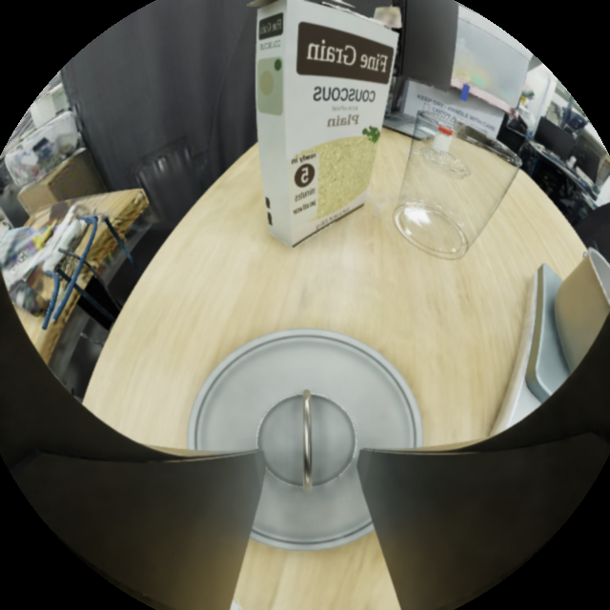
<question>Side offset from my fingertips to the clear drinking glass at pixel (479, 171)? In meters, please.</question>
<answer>I'd say 0.10 meters right.</answer>
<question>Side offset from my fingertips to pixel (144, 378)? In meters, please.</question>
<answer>I'd say 0.10 meters left.</answer>
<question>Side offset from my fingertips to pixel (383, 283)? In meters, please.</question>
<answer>I'd say 0.05 meters right.</answer>
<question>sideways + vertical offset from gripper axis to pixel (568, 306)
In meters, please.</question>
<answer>You'd move 0.18 meters right and 0.06 meters up.</answer>
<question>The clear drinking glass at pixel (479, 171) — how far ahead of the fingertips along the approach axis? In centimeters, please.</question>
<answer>Around 4 centimeters to go.</answer>
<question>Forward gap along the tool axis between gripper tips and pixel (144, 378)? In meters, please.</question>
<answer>0.03 meters in the pointing direction.</answer>
